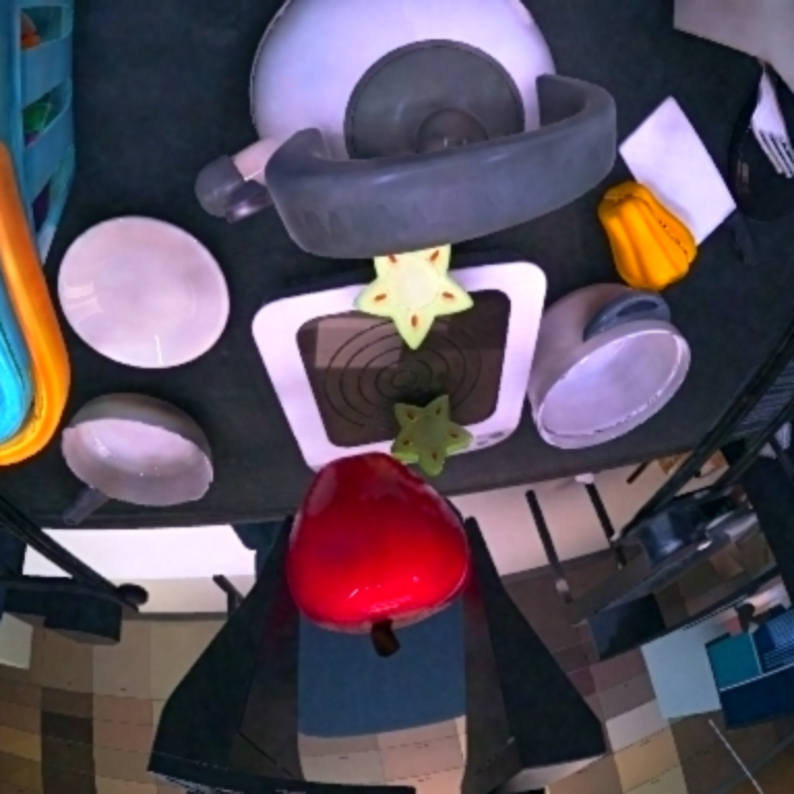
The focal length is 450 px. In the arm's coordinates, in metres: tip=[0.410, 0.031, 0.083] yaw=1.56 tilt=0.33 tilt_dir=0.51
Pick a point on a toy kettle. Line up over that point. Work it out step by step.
Toy kettle: pixel (290, 63)
Going straight down, the gripper lands at: (373, 477)
Offset right in the picture ≈ -0.013 m
Offset up in the picture ≈ 0.117 m
Picture right, in the arm's axes = (cos(yaw), sin(yaw)) = (cos(1.56), sin(1.56)) = (0.011, 1.000)
Picture up, in the arm's axes = (-sin(yaw), cos(yaw)) = (-1.000, 0.011)
Move = offset right · picture right + offset up · picture up = -0.013 · (0.011, 1.000) + 0.117 · (-1.000, 0.011) = (-0.117, -0.012) m
New position = tip + move = (0.410, 0.031) + (-0.117, -0.012) = (0.293, 0.019) m
Distance to move = √((-0.117)² + (-0.012)²) = 0.118 m
Lined up already (within 0.02 m)? 0.118 ≥ 0.02, so no
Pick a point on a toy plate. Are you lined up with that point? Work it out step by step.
Toy plate: pixel (149, 319)
Going straight down, the gripper lands at: (373, 477)
Offset right in the picture ≈ -0.114 m
Offset up in the picture ≈ -0.011 m (measured in the arm's xy plane; from this camera angle, the point appears above the landing spot)
Picture right, in the arm's axes = (cos(yaw), sin(yaw)) = (cos(1.56), sin(1.56)) = (0.011, 1.000)
Picture up, in the arm's axes = (-sin(yaw), cos(yaw)) = (-1.000, 0.011)
Move = offset right · picture right + offset up · picture up = -0.114 · (0.011, 1.000) + (-0.011) · (-1.000, 0.011) = (0.010, -0.114) m
New position = tip + move = (0.410, 0.031) + (0.010, -0.114) = (0.420, -0.083) m
Distance to move = √(0.010² + (-0.114)²) = 0.114 m
Lined up (within 0.02 m)? 0.114 ≥ 0.02, so no
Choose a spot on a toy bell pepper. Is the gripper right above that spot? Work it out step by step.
Toy bell pepper: pixel (656, 247)
Going straight down, the gripper lands at: (373, 477)
Offset right in the picture ≈ 0.162 m
Offset up in the picture ≈ 0.032 m
Picture right, in the arm's axes = (cos(yaw), sin(yaw)) = (cos(1.56), sin(1.56)) = (0.011, 1.000)
Picture up, in the arm's axes = (-sin(yaw), cos(yaw)) = (-1.000, 0.011)
Move = offset right · picture right + offset up · picture up = 0.162 · (0.011, 1.000) + 0.032 · (-1.000, 0.011) = (-0.030, 0.162) m
New position = tip + move = (0.410, 0.031) + (-0.030, 0.162) = (0.380, 0.193) m
Distance to move = √((-0.030)² + 0.162²) = 0.165 m
Lined up (within 0.02 m)? 0.165 ≥ 0.02, so no
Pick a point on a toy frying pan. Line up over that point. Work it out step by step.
Toy frying pan: pixel (174, 449)
Going straight down, the gripper lands at: (373, 477)
Offset right in the picture ≈ -0.146 m
Offset up in the picture ≈ -0.136 m (measured in the arm's xy plane; from this camera angle, the point appears above the landing spot)
Picture right, in the arm's axes = (cos(yaw), sin(yaw)) = (cos(1.56), sin(1.56)) = (0.011, 1.000)
Picture up, in the arm's axes = (-sin(yaw), cos(yaw)) = (-1.000, 0.011)
Move = offset right · picture right + offset up · picture up = -0.146 · (0.011, 1.000) + (-0.136) · (-1.000, 0.011) = (0.134, -0.147) m
New position = tip + move = (0.410, 0.031) + (0.134, -0.147) = (0.544, -0.116) m
Distance to move = √(0.134² + (-0.147)²) = 0.199 m
Lined up already (within 0.02 m)? 0.199 ≥ 0.02, so no
